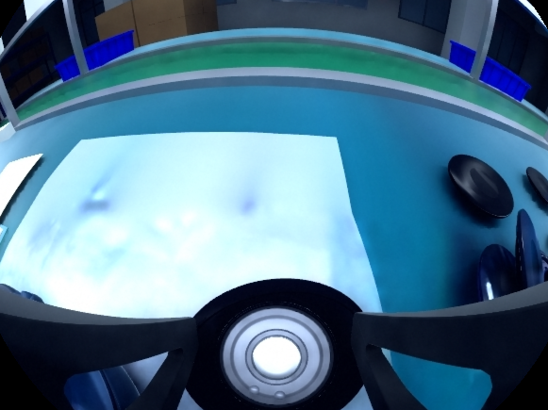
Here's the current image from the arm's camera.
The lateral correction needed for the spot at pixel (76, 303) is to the left.
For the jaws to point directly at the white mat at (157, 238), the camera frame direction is up.
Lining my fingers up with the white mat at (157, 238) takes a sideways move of 6.4 cm to the left.
